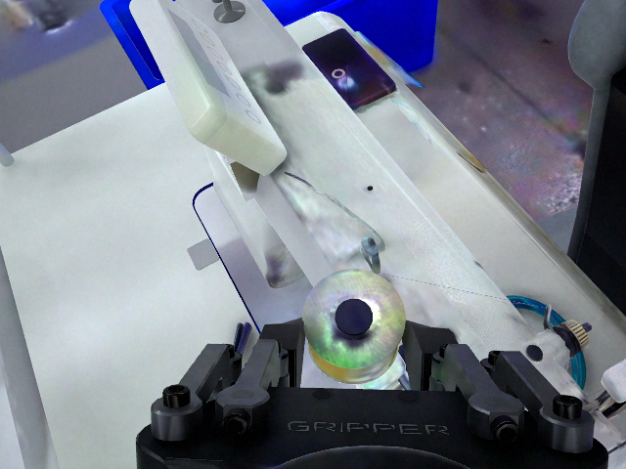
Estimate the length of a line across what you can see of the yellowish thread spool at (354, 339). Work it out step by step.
Physical size ≈ 4.6 cm
Edge pixels: (354, 268), (354, 384)
Size in pixels = 384 - 268 = 116 px
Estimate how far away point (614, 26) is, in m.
0.495
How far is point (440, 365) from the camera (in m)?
0.164
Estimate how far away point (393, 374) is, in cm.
28.7
